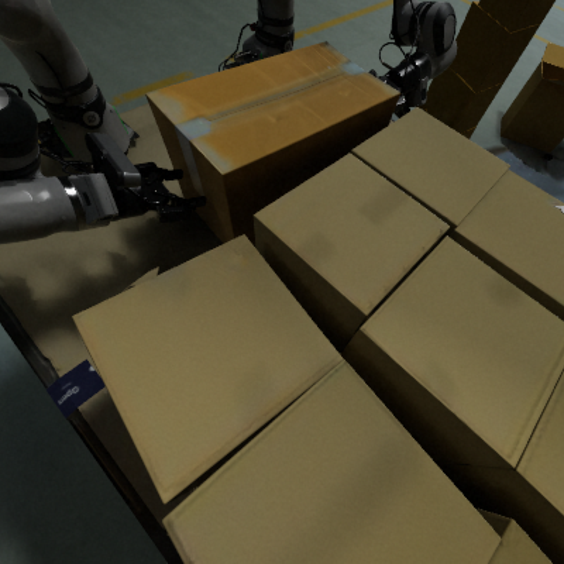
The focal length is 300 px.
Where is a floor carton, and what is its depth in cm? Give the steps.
Pixel: (482, 51)
Edges: (457, 35), (517, 61)
Apparent size = √((517 − 457)² + (61 − 35)²) = 65 px
Physical size ≈ 39.7 cm
Depth = focal length × physical size / apparent size = 300 × 39.7 / 65 = 183.2 cm
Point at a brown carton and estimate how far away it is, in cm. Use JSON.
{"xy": [446, 164], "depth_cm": 64.3}
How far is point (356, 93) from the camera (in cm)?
67.6
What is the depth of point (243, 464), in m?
0.337
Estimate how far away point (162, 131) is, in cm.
62.3
